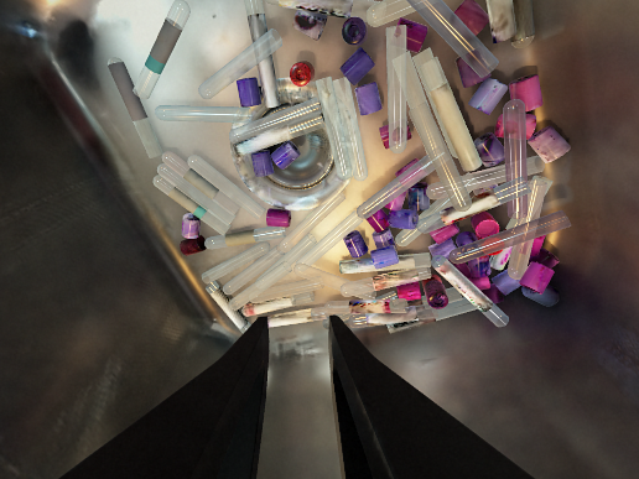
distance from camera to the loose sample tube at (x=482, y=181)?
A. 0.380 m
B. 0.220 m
B
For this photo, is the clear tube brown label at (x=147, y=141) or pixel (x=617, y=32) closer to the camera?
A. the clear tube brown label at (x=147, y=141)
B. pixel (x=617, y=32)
B
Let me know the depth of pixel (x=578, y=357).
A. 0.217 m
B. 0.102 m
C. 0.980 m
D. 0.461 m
A
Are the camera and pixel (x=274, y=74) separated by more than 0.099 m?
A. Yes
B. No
A
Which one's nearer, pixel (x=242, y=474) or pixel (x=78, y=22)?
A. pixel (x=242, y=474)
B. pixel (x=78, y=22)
A
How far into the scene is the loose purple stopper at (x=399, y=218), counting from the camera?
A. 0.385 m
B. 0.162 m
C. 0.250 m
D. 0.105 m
C
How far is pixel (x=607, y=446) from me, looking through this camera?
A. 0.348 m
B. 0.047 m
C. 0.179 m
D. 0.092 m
C
